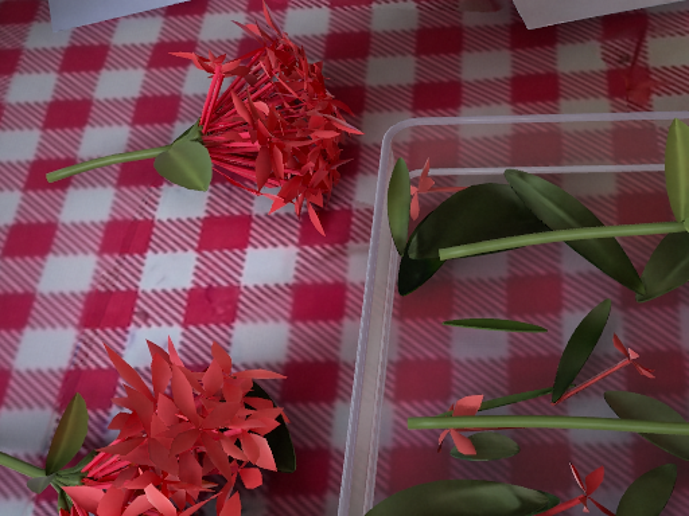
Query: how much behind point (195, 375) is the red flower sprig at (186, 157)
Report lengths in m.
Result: 0.055
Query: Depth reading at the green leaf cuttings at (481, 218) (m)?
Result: 0.297
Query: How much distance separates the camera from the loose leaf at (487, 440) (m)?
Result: 0.262
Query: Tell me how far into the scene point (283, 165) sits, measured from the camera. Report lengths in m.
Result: 0.301
